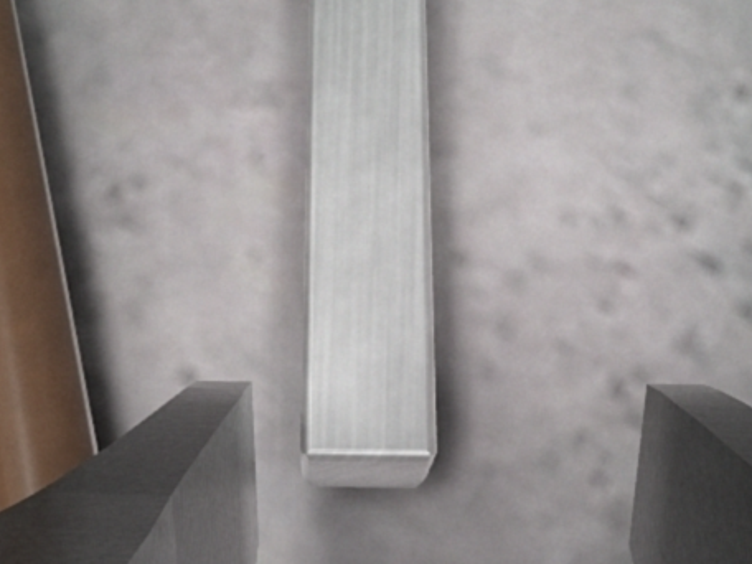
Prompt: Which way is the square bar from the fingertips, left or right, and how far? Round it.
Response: About 1 centimeter left.

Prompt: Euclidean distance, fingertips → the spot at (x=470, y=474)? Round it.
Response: The fingertips are 4 centimeters from the spot at (x=470, y=474).

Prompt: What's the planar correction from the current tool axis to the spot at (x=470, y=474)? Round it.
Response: Aligning the claw with the spot at (x=470, y=474) in gripper coordinates takes 1 centimeter to the right and 2 centimeters down.

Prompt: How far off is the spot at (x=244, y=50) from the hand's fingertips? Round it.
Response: Something like 9 centimeters.

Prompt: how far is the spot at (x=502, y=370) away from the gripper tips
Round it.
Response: roughly 5 centimeters

